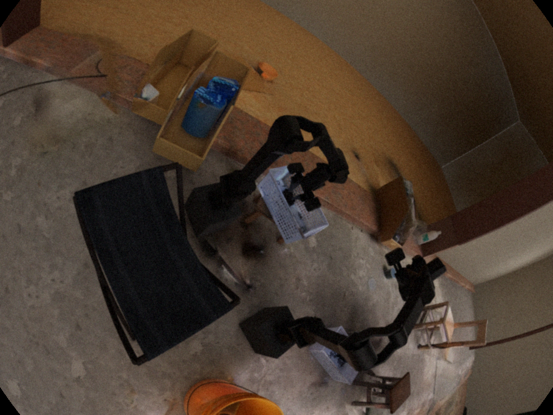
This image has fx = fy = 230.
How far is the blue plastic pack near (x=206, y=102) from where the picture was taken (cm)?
76.2
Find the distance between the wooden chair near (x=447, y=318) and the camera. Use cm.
132.8
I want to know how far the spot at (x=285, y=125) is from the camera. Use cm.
47.8
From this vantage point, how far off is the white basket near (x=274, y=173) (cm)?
87.7
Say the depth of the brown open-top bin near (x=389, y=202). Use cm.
155.6
